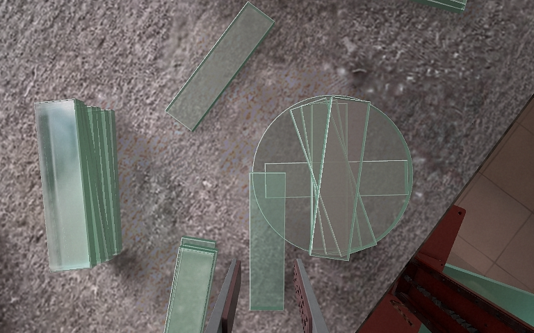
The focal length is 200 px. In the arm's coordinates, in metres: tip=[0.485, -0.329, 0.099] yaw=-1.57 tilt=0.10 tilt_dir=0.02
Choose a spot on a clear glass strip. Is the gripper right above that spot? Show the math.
Clear glass strip: pixel (266, 269)
Going straight down, the gripper lands at: (267, 265)
Error right in the picture ≈ 0.000 m
Error up in the picture ≈ -0.004 m
Picture right, in the arm's axes = (cos(yaw), sin(yaw)) = (cos(-1.57), sin(-1.57)) = (0.001, -1.000)
Picture up, in the arm's axes = (-sin(yaw), cos(yaw)) = (1.000, 0.001)
Move = error right × picture right + error up × picture up = 0.000 × (0.001, -1.000) + (-0.004) × (1.000, 0.001) = (-0.004, 0.000) m
New position = tip + move = (0.485, -0.329) + (-0.004, 0.000) = (0.481, -0.329) m
Distance to move = √((-0.004)² + 0.000²) = 0.004 m
Lined up (within 0.02 m)? 0.004 < 0.02, so yes
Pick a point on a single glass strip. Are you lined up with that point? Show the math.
Single glass strip: pixel (200, 91)
Going straight down, the gripper lands at: (267, 265)
Error right in the picture ≈ -0.057 m
Error up in the picture ≈ 0.150 m
Picture right, in the arm's axes = (cos(yaw), sin(yaw)) = (cos(-1.57), sin(-1.57)) = (0.001, -1.000)
Picture up, in the arm's axes = (-sin(yaw), cos(yaw)) = (1.000, 0.001)
Move = error right × picture right + error up × picture up = -0.057 × (0.001, -1.000) + 0.150 × (1.000, 0.001) = (0.150, 0.057) m
New position = tip + move = (0.485, -0.329) + (0.150, 0.057) = (0.635, -0.272) m
Distance to move = √(0.150² + 0.057²) = 0.160 m
Lined up (within 0.02 m)? 0.160 ≥ 0.02, so no
